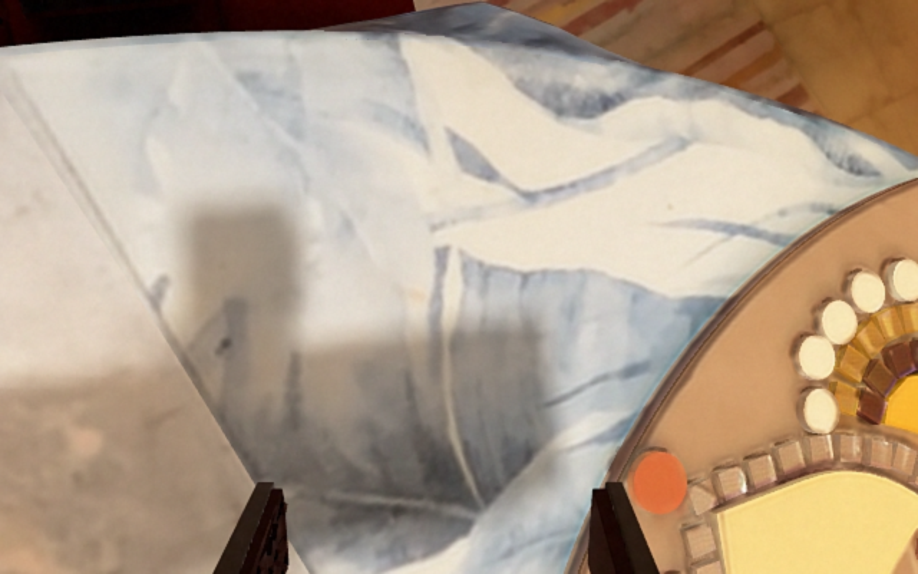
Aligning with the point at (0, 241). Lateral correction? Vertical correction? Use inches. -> 4 left and 2 up
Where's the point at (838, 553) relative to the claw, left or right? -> right
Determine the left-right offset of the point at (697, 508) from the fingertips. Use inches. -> 3 right
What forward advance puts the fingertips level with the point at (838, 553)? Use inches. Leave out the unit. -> 3
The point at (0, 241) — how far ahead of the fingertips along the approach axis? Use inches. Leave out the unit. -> 2
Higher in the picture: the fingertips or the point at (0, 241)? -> the point at (0, 241)
